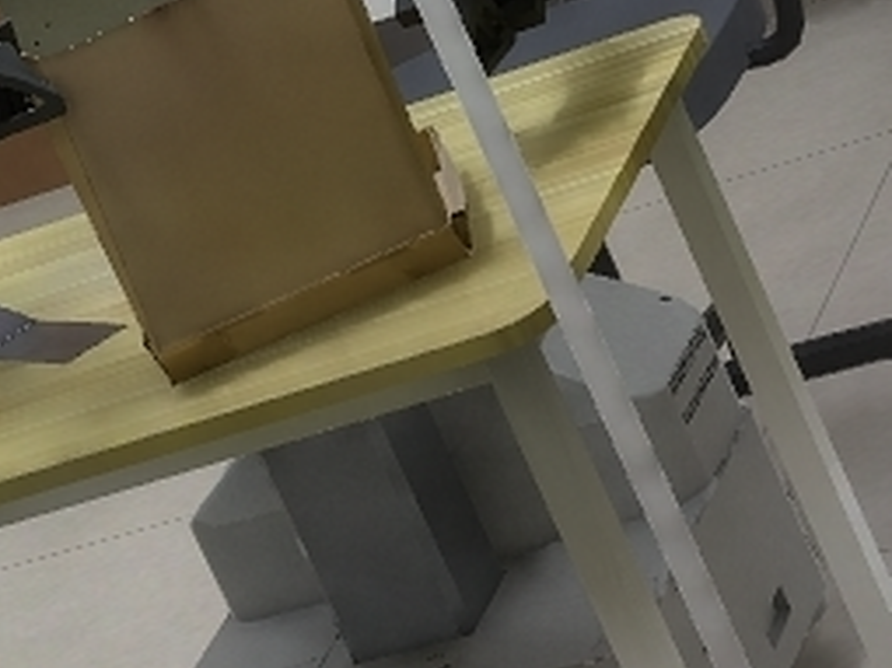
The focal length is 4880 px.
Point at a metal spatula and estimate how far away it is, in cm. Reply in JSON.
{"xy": [1, 340], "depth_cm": 389.8}
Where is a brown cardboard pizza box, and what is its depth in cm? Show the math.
Location: (204, 176)
Opposite edges: (91, 223), (398, 89)
Span in pixels = √((398 − 91)² + (223 − 89)²) = 335 px
Physical span ≈ 24.2 cm
Depth = focal length × physical span / span in pixels = 4880 × 24.2 / 335 = 352.5 cm
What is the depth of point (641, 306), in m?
4.427
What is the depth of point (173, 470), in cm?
358.6
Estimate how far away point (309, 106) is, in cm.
352.3
